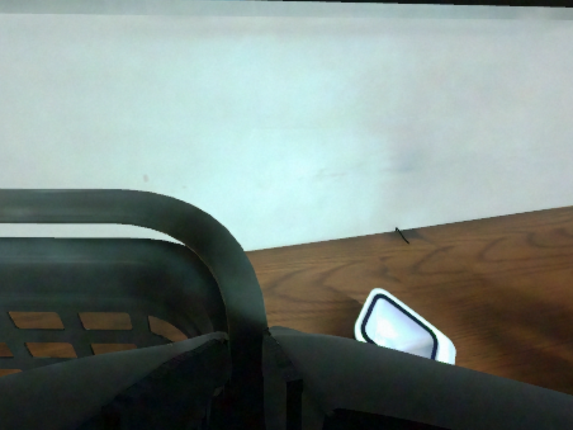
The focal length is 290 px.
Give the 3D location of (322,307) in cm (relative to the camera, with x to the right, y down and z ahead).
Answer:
(5.0, 14.0, 45.3)

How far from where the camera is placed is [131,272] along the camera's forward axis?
5.08 inches

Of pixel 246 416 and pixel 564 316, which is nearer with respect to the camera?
pixel 246 416

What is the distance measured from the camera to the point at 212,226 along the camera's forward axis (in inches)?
4.35

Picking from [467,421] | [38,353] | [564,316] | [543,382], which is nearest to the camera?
[467,421]

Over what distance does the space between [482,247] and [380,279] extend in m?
0.24

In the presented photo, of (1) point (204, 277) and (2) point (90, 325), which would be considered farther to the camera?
(2) point (90, 325)

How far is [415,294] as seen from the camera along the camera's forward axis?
48.7cm

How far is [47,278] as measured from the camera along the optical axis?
128 mm

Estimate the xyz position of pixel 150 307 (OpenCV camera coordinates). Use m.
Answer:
(-0.067, 0.045, 0.137)

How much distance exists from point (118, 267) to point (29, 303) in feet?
0.17

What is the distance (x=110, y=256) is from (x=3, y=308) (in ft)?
0.21

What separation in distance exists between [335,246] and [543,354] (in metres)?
0.31

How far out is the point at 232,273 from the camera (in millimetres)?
95

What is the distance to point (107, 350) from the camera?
369 mm

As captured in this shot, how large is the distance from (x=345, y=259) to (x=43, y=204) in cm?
48.5

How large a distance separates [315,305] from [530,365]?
0.27m

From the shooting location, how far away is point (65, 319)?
5.49 inches

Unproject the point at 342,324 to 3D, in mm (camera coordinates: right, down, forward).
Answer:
(76, 155, 432)

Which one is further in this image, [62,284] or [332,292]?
[332,292]

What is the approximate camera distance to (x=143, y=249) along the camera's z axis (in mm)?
134

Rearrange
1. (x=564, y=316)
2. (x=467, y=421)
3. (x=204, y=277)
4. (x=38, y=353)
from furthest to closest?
(x=564, y=316), (x=38, y=353), (x=204, y=277), (x=467, y=421)

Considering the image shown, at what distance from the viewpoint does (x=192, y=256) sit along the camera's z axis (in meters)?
0.13
